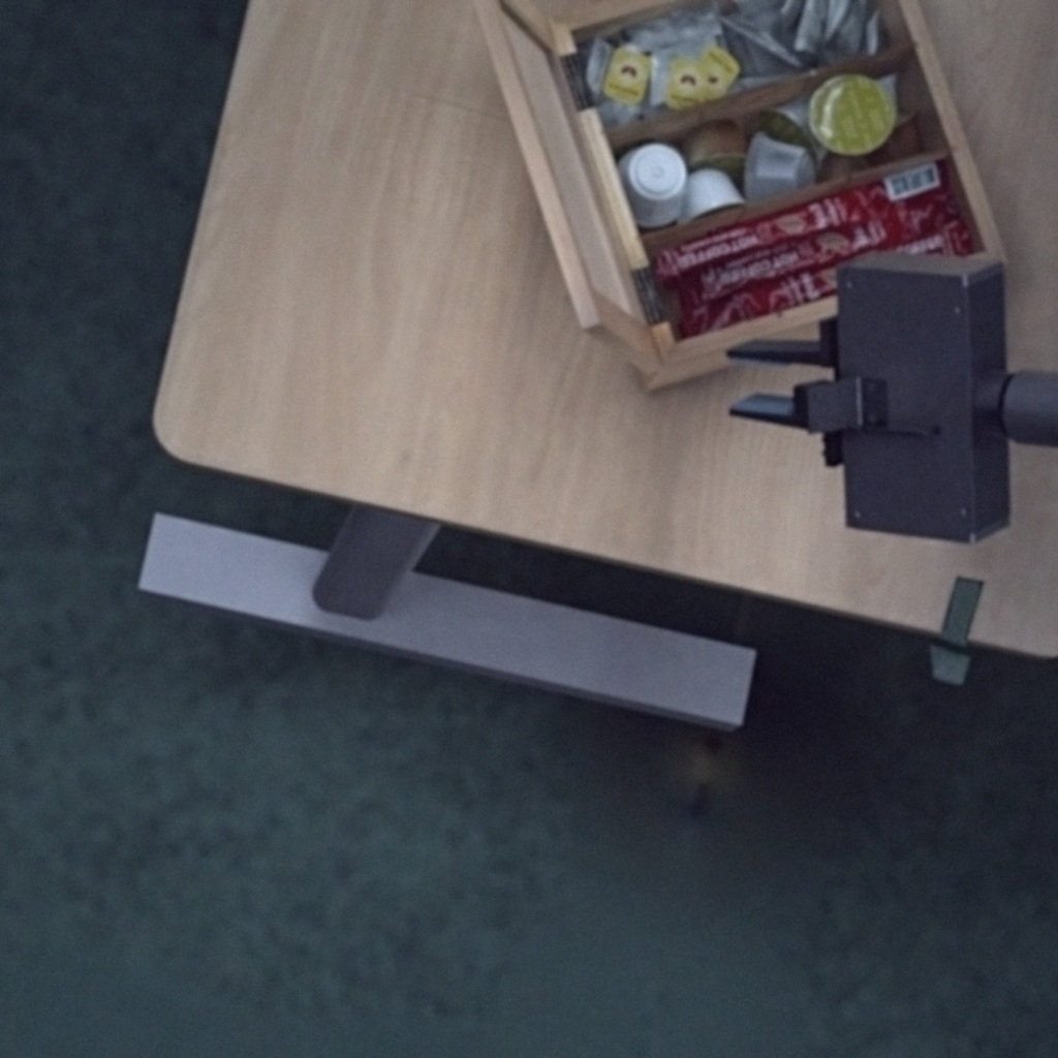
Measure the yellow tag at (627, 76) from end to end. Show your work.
True span: about 3.2 cm
Opposite edges: (620, 101), (634, 52)
Span in pixels = sqrt((634 - 620)^2 + (101 - 52)^2) = 51 px
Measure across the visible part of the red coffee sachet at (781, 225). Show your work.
True span: about 14.1 cm
Opposite edges: (658, 259), (872, 202)
Span in pixels = sqrt((872 - 658)^2 + (259 - 202)^2) = 221 px
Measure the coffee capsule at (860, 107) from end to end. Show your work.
True span: about 5.3 cm
Opposite edges: (818, 139), (884, 90)
Span in pixels = sqrt((884 - 818)^2 + (139 - 90)^2) = 82 px
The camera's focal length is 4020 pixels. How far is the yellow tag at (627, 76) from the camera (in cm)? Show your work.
Distance from the camera = focal length * true span / span in pixels = 4020 * 3.2 / 51 = 252.2 cm
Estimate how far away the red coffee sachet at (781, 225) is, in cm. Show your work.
Distance from the camera = focal length * true span / span in pixels = 4020 * 14.1 / 221 = 256.5 cm
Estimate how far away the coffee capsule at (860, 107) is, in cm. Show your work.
Distance from the camera = focal length * true span / span in pixels = 4020 * 5.3 / 82 = 259.8 cm
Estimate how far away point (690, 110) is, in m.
2.479
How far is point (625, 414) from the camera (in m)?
2.519
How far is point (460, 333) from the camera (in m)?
2.513
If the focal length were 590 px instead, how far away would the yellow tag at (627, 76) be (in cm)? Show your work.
Distance from the camera = focal length * true span / span in pixels = 590 * 3.2 / 51 = 37.0 cm
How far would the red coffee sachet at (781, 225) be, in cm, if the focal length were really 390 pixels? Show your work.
Distance from the camera = focal length * true span / span in pixels = 390 * 14.1 / 221 = 24.9 cm
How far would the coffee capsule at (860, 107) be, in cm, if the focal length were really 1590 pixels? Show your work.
Distance from the camera = focal length * true span / span in pixels = 1590 * 5.3 / 82 = 102.8 cm
